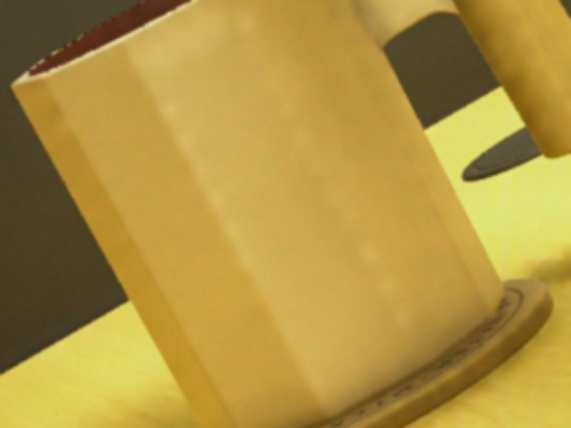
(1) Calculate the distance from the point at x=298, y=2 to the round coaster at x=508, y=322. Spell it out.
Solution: four inches
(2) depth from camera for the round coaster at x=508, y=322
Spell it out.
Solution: thirty-one inches
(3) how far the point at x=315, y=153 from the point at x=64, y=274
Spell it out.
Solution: sixteen inches
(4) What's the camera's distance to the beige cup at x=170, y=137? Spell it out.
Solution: thirty inches
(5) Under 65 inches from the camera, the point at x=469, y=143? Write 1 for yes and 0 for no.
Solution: 1
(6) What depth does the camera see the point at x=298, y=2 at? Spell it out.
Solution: thirty-one inches
